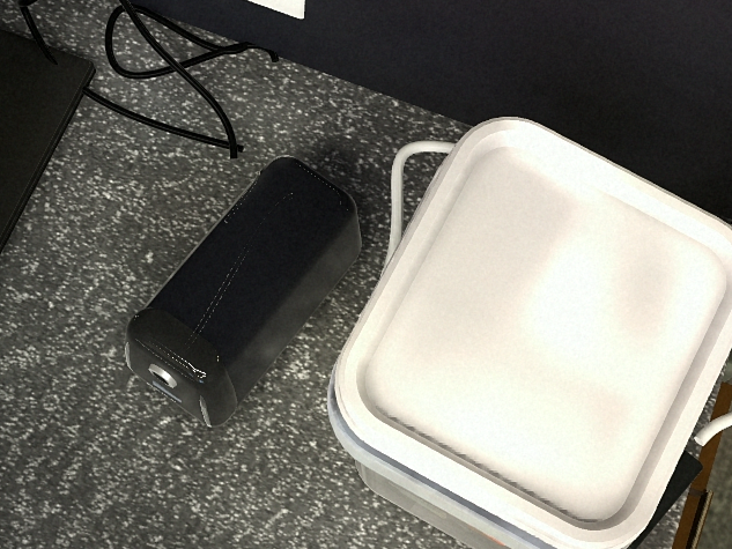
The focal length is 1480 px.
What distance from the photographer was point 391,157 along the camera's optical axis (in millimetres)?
1072

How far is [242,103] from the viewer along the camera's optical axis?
1.078 meters

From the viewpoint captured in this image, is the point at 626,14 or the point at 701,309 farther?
the point at 626,14

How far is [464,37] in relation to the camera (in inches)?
37.72

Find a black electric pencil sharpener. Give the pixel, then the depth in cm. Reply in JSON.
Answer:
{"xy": [294, 272], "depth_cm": 94.4}

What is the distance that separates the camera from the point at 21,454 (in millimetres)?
998

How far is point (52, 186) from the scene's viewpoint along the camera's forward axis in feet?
3.453

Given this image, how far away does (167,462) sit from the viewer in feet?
3.285

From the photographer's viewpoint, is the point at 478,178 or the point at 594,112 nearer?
the point at 478,178

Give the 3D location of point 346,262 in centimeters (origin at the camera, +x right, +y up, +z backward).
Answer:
(-1.4, 0.8, -101.9)

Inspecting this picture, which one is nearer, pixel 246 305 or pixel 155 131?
pixel 246 305

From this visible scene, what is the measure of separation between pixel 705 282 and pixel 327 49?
0.362 m

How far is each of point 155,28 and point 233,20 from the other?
0.068m

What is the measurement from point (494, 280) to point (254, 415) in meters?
0.277

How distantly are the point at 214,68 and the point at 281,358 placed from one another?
224 millimetres

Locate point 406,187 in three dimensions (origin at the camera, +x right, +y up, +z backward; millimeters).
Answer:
(29, 62, -1067)

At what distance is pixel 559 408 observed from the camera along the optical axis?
0.779 metres

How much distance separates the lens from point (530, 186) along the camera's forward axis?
0.813 metres
